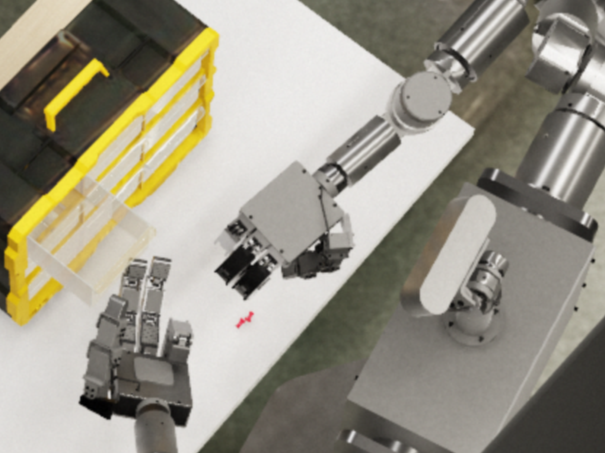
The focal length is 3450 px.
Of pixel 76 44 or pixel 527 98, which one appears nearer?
pixel 76 44

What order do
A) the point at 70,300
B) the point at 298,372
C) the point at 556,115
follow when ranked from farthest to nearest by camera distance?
the point at 298,372 → the point at 70,300 → the point at 556,115

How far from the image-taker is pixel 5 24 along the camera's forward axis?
5.62 m

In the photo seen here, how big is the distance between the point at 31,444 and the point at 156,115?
464 mm

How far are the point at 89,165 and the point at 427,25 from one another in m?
1.41

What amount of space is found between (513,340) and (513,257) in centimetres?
10.5

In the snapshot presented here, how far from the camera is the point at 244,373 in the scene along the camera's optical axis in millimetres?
4593

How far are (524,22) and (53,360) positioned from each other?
2.518 feet

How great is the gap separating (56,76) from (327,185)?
0.38 m

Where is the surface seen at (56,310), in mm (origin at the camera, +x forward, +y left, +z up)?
(4611, 329, -113)

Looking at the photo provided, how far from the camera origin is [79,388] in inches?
179.93

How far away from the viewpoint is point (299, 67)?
4.77 meters

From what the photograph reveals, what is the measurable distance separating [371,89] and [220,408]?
515 mm

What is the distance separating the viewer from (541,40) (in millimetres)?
4341

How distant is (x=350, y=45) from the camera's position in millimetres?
4791

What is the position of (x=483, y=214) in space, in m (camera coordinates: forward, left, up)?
(3.913, -0.205, 0.013)

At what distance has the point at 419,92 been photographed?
14.452 ft

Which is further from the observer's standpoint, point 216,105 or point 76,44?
point 216,105

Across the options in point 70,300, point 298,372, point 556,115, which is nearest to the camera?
point 556,115

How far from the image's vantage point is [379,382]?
4.00 m

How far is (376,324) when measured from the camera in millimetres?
5449

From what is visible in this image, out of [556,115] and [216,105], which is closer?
[556,115]

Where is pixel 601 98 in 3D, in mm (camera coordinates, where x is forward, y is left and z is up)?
(4226, -366, 157)
